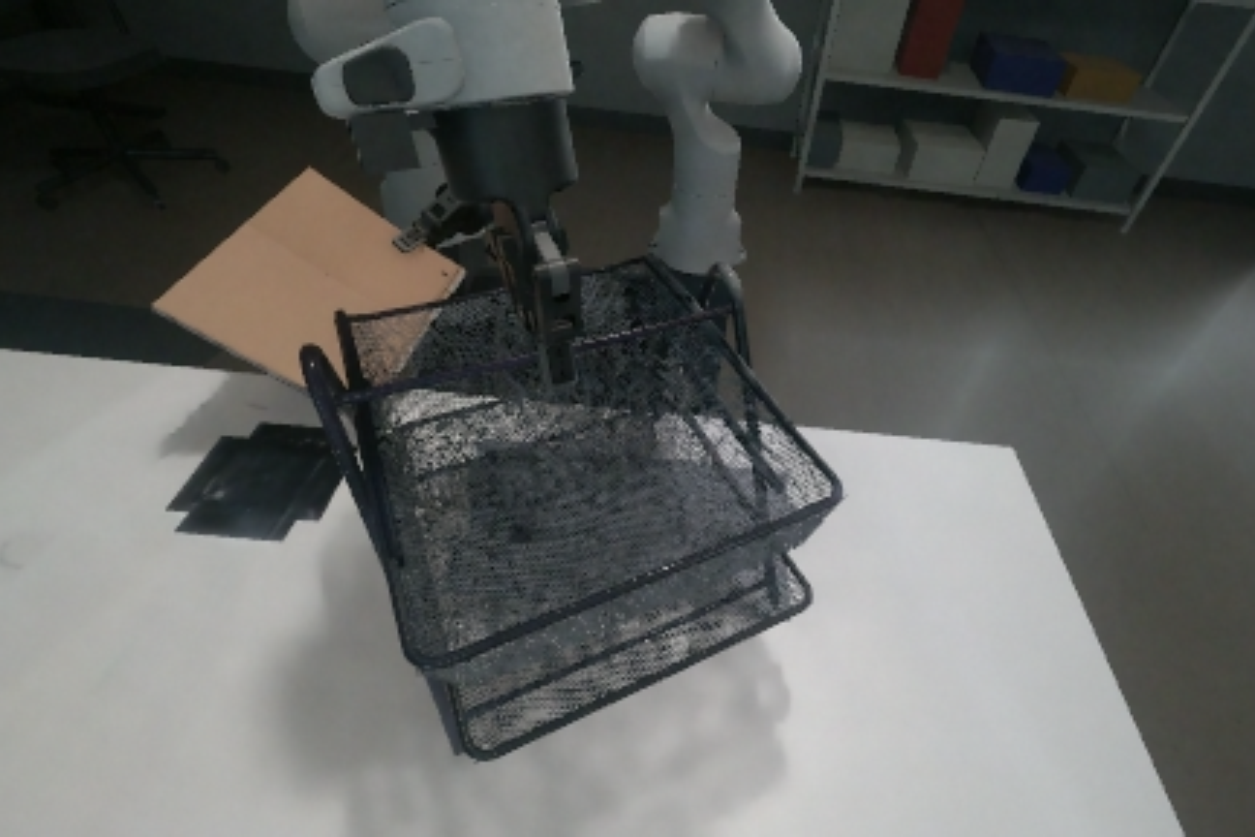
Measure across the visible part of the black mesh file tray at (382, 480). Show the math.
Real size ≈ 27.5 cm
Opposite edges: (378, 553), (754, 376)
Size in pixels = √((754 - 378)² + (553 - 376)²) = 416 px
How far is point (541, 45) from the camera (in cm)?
31.4
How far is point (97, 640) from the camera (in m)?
0.506
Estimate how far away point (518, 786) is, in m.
0.458
